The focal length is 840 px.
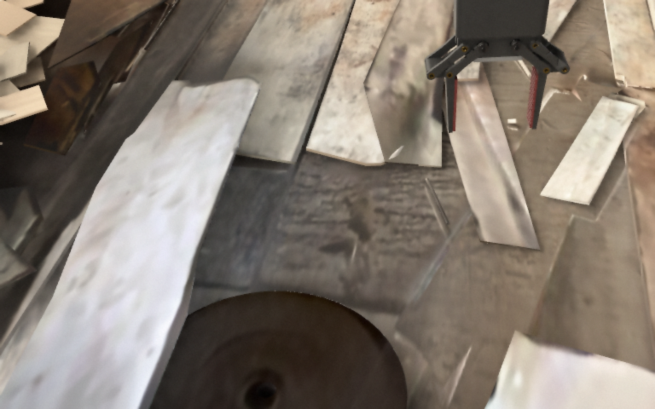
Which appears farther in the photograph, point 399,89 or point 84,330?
point 399,89

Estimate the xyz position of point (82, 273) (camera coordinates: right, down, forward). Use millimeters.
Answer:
(-230, 65, 794)

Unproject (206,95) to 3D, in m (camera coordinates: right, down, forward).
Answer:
(-0.149, -0.134, 1.041)

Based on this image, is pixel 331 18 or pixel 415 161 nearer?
pixel 415 161

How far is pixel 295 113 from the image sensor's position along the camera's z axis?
1078 millimetres

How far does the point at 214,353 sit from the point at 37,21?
2.150 feet

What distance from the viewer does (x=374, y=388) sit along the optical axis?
0.71 meters

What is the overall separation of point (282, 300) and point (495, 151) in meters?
0.36

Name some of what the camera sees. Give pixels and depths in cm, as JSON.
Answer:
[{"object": "small flat scrap", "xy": [641, 106], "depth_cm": 105.0}, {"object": "white wood strip", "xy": [571, 187], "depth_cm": 94.5}, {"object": "long whitish wood plank", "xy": [129, 295], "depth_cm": 77.1}]

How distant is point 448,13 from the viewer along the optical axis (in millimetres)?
1270

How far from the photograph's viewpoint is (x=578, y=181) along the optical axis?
95.1 cm

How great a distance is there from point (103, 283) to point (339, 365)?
23.5 cm

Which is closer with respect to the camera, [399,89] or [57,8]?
[399,89]

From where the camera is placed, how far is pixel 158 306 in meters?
0.76

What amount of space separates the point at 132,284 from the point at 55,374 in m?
0.12

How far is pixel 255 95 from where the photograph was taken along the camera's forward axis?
1.04m

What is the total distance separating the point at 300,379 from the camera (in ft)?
2.35

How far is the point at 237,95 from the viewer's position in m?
1.04
